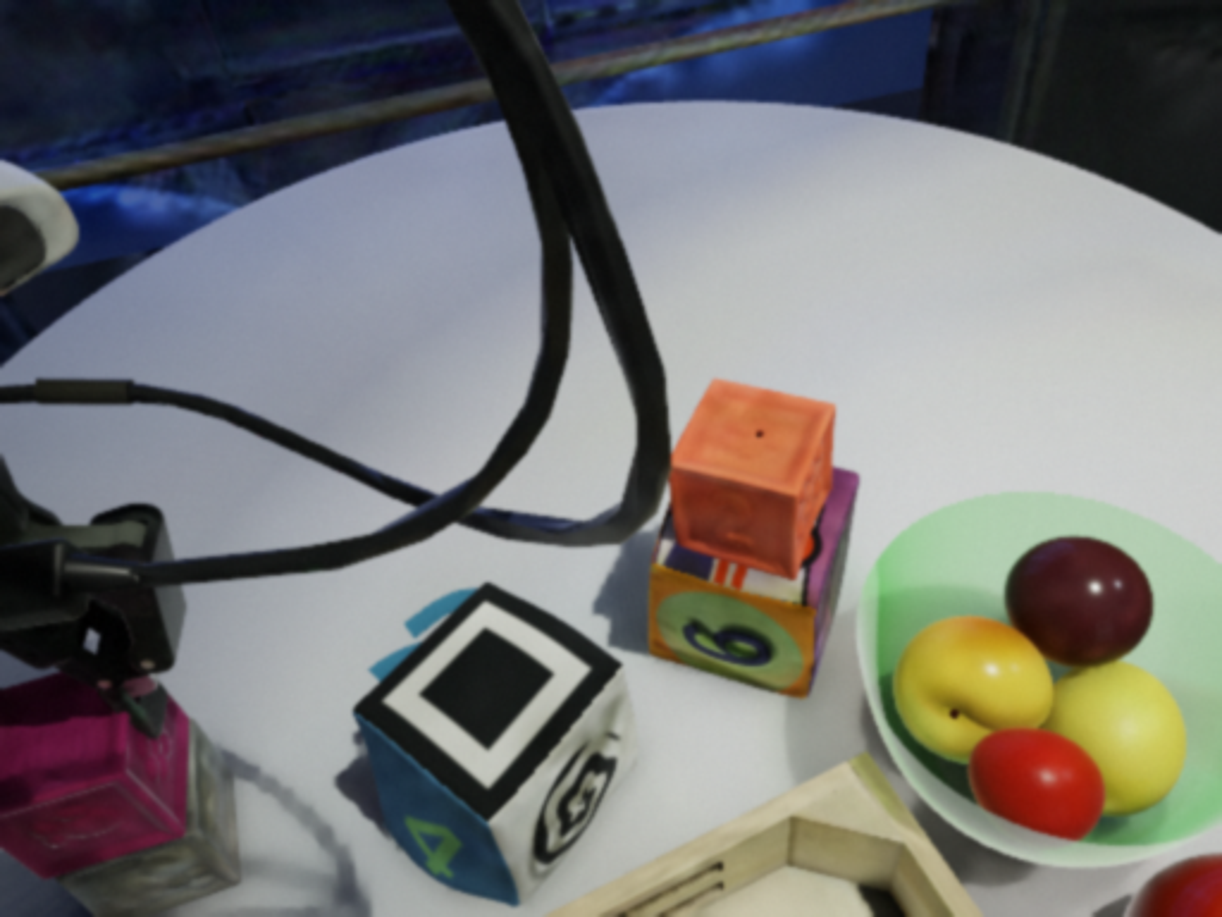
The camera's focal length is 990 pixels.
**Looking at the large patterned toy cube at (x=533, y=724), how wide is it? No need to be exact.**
11 cm

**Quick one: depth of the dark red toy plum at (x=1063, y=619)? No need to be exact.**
39 cm

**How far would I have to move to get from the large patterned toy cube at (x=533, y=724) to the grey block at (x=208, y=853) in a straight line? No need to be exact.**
15 cm

